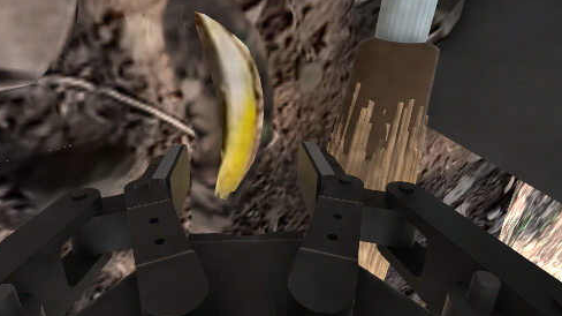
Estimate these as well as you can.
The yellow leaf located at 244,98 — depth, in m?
0.185 metres

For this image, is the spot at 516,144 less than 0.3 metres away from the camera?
yes

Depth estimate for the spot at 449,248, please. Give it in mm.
88 millimetres

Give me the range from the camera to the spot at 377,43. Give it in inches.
6.5 inches

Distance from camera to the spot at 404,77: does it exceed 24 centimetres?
no

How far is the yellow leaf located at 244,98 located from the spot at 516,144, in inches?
6.8 inches

